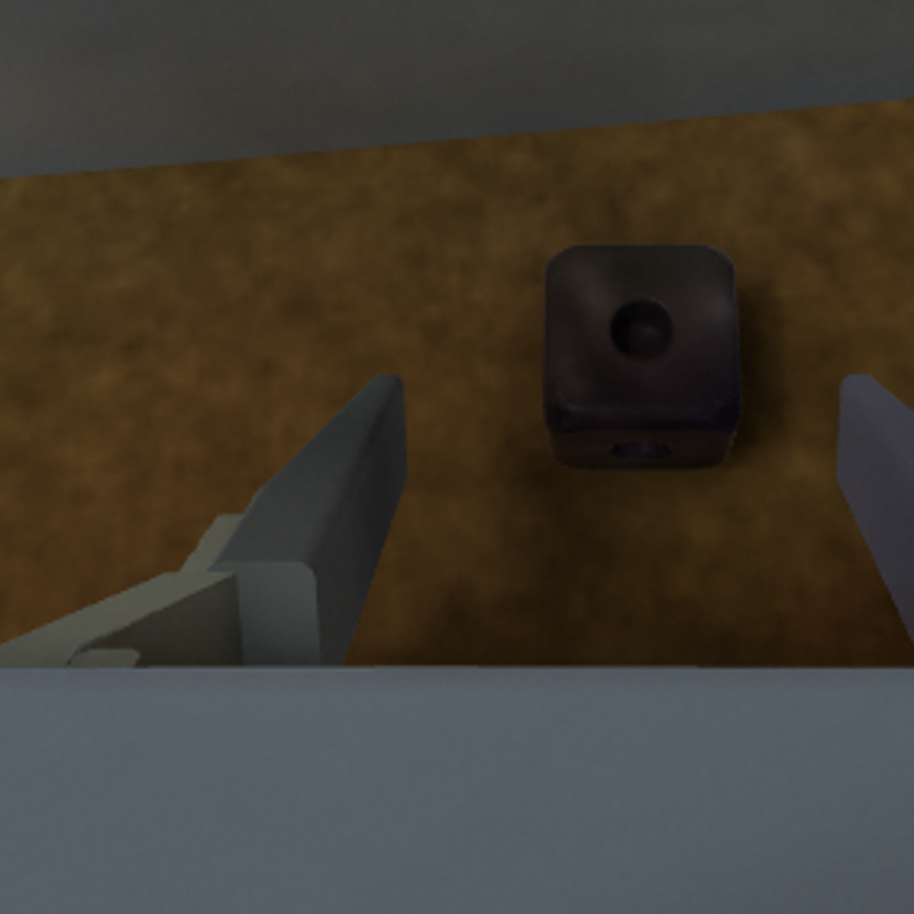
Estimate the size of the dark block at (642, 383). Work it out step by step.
Real size: about 4.5 cm
Opposite edges: (642, 245), (642, 470)
Size in pixels = 470 - 245 = 225 px
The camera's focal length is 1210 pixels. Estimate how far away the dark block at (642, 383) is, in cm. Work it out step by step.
Depth = focal length * real size / size in pixels = 1210 * 4.5 / 225 = 24.2 cm
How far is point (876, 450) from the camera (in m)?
0.166
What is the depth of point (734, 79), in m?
0.261
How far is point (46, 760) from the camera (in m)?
0.083
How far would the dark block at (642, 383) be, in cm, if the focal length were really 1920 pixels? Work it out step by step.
Depth = focal length * real size / size in pixels = 1920 * 4.5 / 225 = 38.4 cm
